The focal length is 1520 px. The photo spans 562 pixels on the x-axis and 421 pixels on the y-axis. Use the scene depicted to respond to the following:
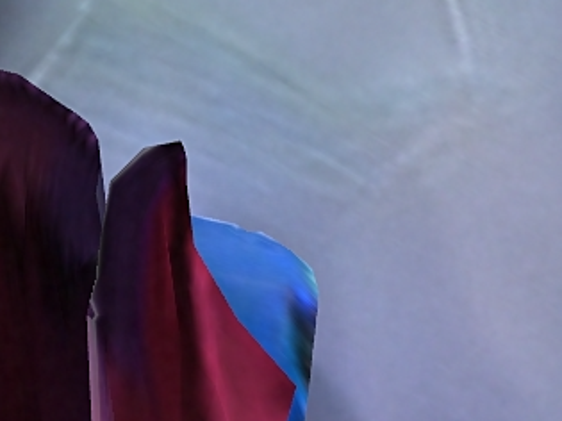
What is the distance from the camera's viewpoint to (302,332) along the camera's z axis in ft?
1.000

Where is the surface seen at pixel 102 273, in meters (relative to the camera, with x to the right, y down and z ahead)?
(-0.034, 0.012, 0.290)

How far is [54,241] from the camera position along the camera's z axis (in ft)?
1.004

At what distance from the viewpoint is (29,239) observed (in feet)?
1.004

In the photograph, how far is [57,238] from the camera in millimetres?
306

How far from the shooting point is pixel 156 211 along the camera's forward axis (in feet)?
0.936

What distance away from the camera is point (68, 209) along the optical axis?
1.015ft

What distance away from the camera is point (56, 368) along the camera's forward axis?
0.307 m

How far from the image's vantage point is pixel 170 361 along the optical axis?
0.276 meters

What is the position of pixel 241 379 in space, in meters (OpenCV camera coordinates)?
(-0.007, 0.030, 0.271)

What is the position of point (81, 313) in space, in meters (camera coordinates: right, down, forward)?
(-0.040, 0.021, 0.303)

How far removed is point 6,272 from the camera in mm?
308

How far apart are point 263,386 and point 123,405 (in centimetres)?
2.7
